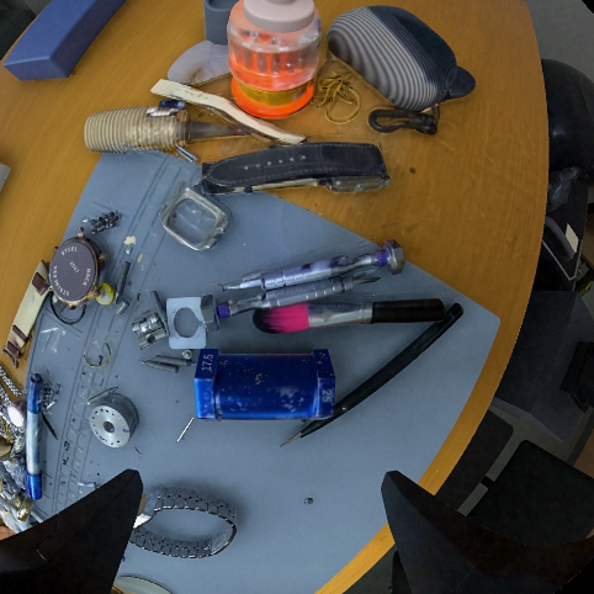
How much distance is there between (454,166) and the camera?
19.1 cm

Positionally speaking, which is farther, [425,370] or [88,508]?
[425,370]

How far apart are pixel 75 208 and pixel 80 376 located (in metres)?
0.12

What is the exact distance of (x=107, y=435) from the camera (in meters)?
0.15

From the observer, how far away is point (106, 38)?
0.487ft

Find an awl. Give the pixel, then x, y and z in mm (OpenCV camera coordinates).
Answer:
(127, 138), at (-102, -97, 139)

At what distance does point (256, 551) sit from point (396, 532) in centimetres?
19.2

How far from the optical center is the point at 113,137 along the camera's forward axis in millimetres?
136

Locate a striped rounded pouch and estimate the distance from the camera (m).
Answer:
[410, 58], 0.143 m

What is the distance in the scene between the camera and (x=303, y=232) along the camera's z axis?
0.18 meters

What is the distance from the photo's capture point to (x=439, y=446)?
198mm

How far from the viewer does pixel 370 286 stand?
0.604ft

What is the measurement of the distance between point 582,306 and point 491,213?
0.19 meters

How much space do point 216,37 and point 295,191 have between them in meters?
0.14

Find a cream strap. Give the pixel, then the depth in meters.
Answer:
[194,97], 0.154 meters

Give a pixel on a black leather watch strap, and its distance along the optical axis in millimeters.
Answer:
(327, 160), 163 millimeters

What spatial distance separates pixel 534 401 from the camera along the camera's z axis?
0.22 metres

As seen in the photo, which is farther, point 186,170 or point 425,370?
point 425,370

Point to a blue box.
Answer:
(81, 21)

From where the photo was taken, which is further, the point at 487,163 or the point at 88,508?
the point at 487,163

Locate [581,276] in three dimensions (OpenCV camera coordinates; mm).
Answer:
(1064, -59, 729)

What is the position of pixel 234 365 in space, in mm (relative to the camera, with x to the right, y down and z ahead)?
(-31, 35, 145)
